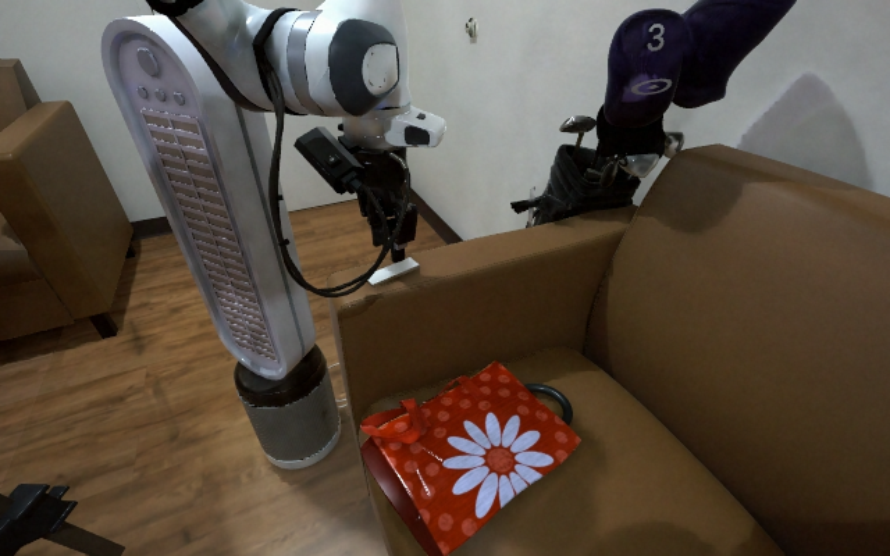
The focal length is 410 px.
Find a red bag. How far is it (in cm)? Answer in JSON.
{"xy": [463, 434], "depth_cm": 63.8}
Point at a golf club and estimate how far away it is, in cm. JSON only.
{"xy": [651, 57], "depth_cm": 55.6}
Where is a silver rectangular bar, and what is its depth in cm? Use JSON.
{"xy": [405, 267], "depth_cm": 67.8}
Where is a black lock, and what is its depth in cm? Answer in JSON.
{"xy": [551, 391], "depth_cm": 76.1}
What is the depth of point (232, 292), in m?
0.84
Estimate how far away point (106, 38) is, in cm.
58.8
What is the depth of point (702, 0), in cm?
53.7
